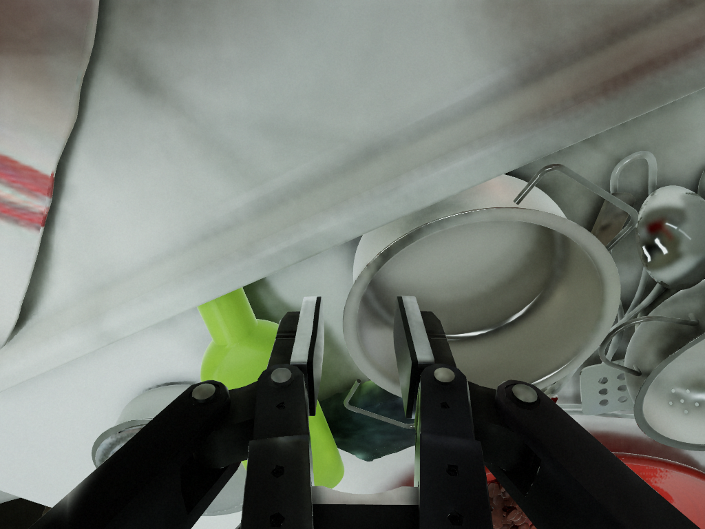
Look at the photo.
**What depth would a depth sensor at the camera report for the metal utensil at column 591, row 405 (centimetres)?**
Looks like 22.1 centimeters.

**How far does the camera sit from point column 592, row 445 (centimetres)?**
It's roughly 8.9 centimeters from the lens.

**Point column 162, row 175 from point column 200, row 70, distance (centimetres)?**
It's about 4.1 centimeters.

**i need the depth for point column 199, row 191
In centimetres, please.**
That's 15.4 centimeters.

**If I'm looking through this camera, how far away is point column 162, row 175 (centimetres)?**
Maybe 15.1 centimeters.

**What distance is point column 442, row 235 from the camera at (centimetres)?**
About 16.8 centimeters from the camera.

